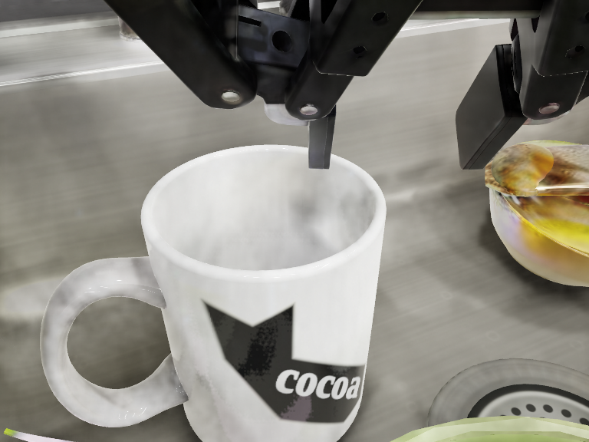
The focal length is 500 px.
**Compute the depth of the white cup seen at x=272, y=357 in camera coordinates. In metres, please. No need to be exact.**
0.16 m

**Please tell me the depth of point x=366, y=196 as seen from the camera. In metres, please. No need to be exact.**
0.19 m

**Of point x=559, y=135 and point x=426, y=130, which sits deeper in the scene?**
Point x=559, y=135

